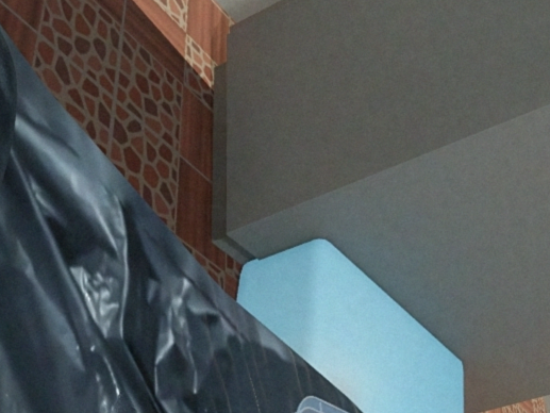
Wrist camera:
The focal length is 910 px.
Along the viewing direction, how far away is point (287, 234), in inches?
55.1 in.
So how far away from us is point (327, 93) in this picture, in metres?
The camera is 1.420 m from point (327, 93).
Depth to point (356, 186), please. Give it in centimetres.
Depth: 130.4 cm.
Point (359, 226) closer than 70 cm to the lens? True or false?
False
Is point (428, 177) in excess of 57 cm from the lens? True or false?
True
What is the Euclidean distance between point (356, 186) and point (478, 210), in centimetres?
That's roughly 19.8 cm.
